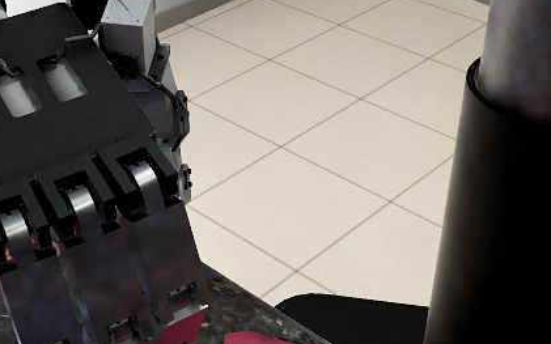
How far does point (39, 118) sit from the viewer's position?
0.431m

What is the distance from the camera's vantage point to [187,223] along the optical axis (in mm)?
418

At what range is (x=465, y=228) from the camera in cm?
81.4

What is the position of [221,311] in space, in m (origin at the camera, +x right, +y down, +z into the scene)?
(-0.040, 0.104, 0.667)

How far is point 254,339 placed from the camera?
638mm

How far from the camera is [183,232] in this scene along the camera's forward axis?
16.47 inches

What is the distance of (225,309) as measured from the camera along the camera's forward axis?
0.669 m

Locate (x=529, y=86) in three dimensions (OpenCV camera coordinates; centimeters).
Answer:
(20.0, -6.7, 71.4)

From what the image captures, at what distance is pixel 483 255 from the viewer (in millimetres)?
807

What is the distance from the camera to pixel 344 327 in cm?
128.2

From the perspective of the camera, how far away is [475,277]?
82.5 cm
